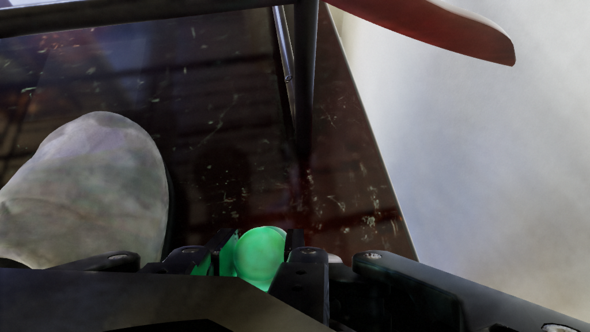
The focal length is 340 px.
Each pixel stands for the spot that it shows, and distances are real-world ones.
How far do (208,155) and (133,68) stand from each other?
0.14 metres

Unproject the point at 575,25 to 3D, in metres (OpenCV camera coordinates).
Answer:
(0.297, -0.149, 0.364)

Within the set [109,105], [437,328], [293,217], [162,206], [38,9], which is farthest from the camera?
[109,105]

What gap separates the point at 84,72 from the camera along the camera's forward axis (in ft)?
1.17

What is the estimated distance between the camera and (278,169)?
0.29 meters

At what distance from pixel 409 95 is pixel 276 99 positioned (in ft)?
1.89

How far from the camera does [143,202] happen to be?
0.23 m

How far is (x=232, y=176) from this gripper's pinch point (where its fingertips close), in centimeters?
14.3

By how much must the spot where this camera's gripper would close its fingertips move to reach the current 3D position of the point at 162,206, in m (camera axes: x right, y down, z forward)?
(-0.078, -0.010, 0.089)

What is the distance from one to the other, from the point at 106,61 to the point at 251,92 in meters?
0.16

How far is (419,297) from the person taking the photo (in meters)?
0.08

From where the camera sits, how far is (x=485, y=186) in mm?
559

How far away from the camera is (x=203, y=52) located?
36.7 cm

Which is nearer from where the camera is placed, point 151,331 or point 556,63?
point 151,331

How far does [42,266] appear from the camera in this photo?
0.546ft

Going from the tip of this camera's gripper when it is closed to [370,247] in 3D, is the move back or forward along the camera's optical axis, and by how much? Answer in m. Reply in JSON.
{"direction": "forward", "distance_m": 0.101}

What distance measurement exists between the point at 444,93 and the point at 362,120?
16.46 inches

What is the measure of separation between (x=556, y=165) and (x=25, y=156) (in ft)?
1.83

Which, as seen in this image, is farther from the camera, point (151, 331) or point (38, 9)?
point (38, 9)

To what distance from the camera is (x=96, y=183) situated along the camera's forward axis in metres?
0.21

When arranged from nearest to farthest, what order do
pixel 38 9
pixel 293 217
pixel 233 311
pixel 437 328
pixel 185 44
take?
pixel 233 311 → pixel 437 328 → pixel 38 9 → pixel 293 217 → pixel 185 44

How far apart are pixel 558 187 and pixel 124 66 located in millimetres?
512

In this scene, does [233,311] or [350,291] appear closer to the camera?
[233,311]

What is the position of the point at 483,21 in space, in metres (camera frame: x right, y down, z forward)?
(0.098, -0.075, 0.178)

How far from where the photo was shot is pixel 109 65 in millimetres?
360

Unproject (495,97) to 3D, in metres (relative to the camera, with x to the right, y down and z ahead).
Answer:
(0.295, -0.101, 0.508)

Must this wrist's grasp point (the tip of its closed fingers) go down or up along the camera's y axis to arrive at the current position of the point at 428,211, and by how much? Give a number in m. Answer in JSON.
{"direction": "down", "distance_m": 0.066}
